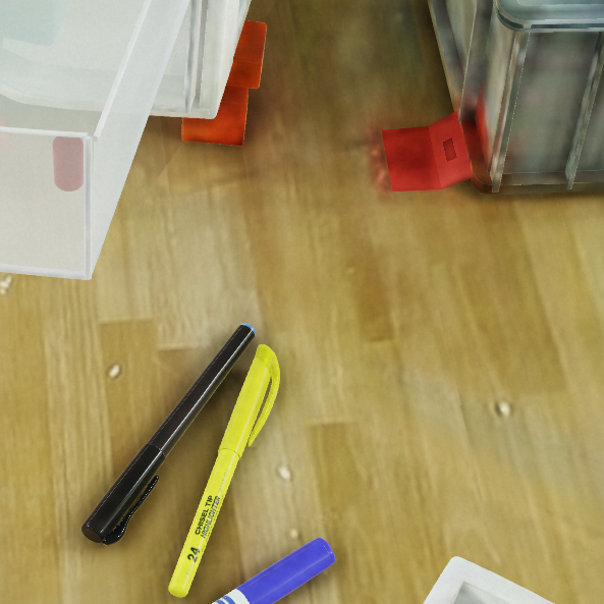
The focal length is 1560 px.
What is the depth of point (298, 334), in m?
0.767
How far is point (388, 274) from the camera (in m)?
0.794
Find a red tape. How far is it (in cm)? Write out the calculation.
Location: (417, 169)
Edges: (388, 164), (465, 146)
Apparent size = √((465 - 388)² + (164 - 146)²) = 79 px
True size ≈ 4.3 cm
Depth = focal length · true size / apparent size = 1560 · 4.3 / 79 = 84.9 cm
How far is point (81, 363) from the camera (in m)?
0.747
